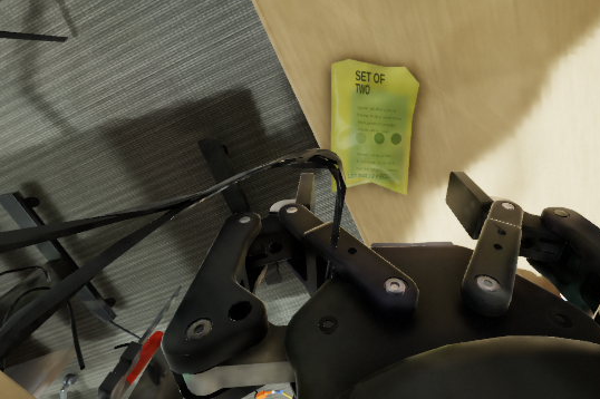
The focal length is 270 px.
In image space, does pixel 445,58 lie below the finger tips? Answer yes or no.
No.
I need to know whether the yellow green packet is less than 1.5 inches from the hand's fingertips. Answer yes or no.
no
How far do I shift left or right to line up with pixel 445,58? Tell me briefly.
Looks like 2 inches right.
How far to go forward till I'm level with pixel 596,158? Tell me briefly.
Around 2 inches to go.
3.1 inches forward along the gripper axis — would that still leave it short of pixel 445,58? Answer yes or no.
no
